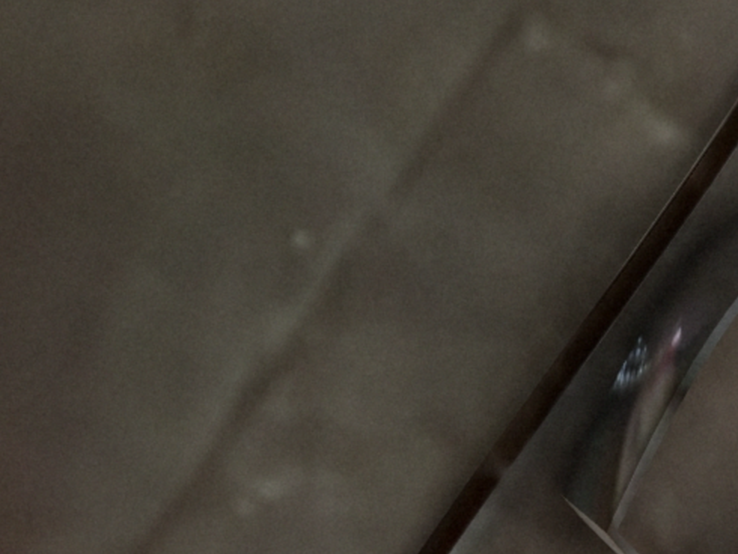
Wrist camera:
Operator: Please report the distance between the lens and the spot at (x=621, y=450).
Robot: Approx. 35.5cm.
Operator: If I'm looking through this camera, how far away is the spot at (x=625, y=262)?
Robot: Approx. 36.4cm.
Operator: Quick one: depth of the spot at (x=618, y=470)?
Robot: Approx. 35.2cm.
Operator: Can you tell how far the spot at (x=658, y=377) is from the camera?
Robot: Approx. 35.3cm.
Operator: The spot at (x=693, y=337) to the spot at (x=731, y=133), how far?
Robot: Approx. 5.2cm.
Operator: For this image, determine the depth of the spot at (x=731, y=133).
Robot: Approx. 35.7cm.
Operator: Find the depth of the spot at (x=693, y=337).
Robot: Approx. 34.7cm.
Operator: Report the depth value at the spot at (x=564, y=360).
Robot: Approx. 36.5cm.
